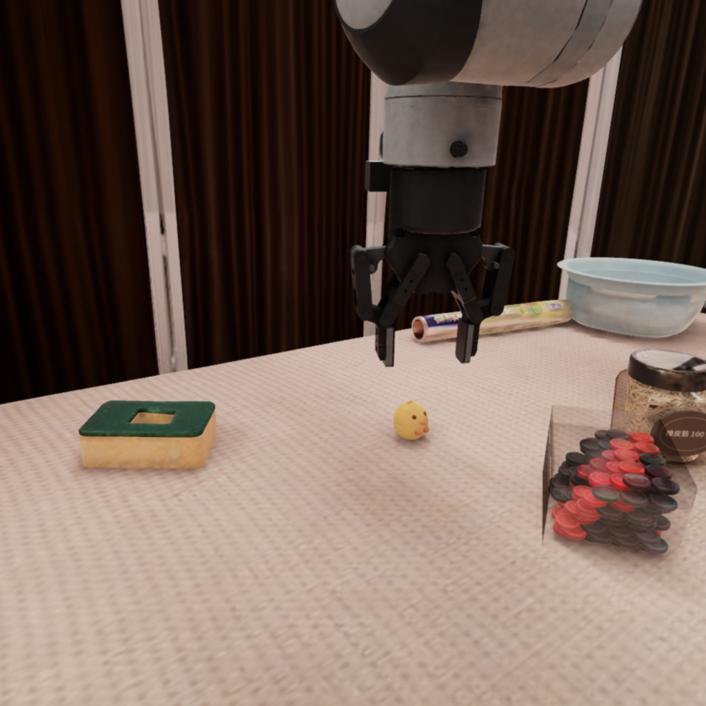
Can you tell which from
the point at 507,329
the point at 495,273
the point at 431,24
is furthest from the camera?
the point at 507,329

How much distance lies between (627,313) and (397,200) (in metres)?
0.589

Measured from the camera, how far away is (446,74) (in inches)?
11.42

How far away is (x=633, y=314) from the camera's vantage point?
2.789ft

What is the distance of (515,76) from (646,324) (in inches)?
25.97

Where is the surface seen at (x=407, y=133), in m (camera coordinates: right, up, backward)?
(0.039, 0.158, -0.391)

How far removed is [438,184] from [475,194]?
0.106 feet

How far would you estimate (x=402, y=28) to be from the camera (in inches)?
10.24

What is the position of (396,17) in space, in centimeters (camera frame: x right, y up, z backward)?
(2.0, 15.9, -25.7)

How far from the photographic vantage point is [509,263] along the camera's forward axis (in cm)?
45.8

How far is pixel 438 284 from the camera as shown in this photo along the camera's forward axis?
0.456 m

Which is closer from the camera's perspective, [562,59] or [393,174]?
[562,59]

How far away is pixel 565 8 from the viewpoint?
0.918ft

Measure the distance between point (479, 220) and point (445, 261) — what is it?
4.2cm

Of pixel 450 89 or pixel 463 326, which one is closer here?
pixel 450 89

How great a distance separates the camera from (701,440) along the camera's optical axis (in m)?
0.475

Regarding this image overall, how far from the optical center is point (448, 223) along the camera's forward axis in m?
0.411
